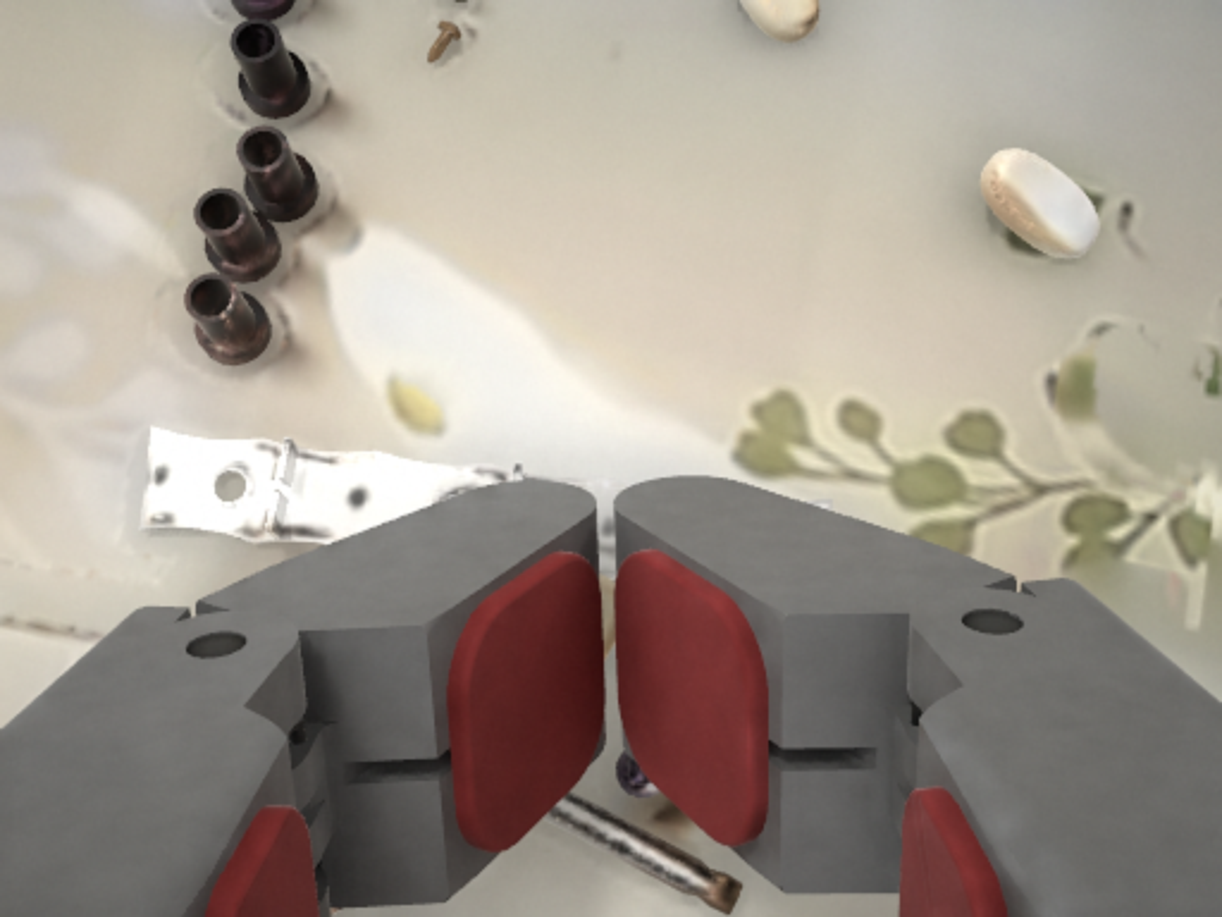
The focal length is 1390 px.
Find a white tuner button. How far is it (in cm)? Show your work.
Position in the image: (1037, 204)
Endpoints: (993, 156), (1087, 250)
Size in the image = √((1087 - 993)² + (250 - 156)²) = 133 px
True size ≈ 2.1 cm
Depth = focal length × true size / size in the image = 1390 × 2.1 / 133 = 21.9 cm
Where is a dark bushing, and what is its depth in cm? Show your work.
Position in the image: (292, 197)
Endpoints: (257, 126), (294, 219)
Size in the image = √((294 - 257)² + (219 - 126)²) = 100 px
True size ≈ 1.6 cm
Depth = focal length × true size / size in the image = 1390 × 1.6 / 100 = 22.2 cm
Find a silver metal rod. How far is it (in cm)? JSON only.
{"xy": [662, 868], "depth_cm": 19.0}
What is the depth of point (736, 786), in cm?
15.4
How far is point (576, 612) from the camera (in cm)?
16.8
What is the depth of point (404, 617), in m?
0.15
